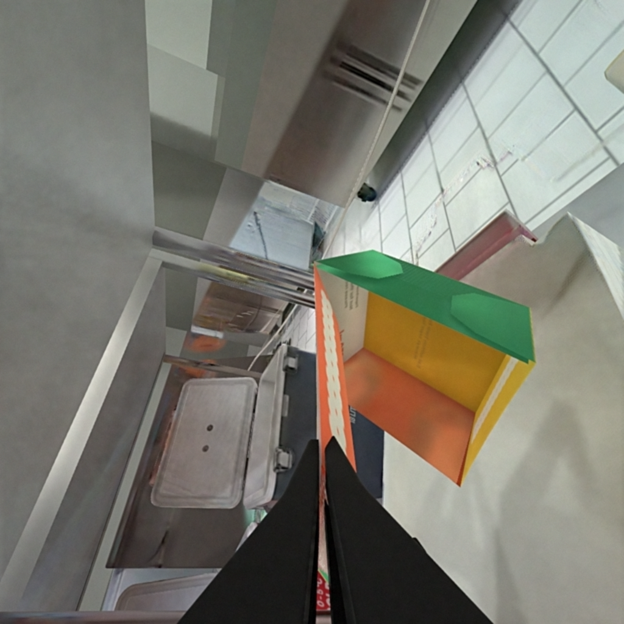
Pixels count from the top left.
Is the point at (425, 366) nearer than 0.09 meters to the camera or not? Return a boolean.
False
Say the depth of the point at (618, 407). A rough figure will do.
The point at (618, 407) sits about 0.20 meters away.
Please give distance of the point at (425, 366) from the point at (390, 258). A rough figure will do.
Looks like 0.08 meters.
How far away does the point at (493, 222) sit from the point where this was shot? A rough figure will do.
Somewhere near 0.38 meters.
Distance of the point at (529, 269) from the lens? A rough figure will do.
0.29 meters or so.
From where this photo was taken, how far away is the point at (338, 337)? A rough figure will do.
0.16 meters.
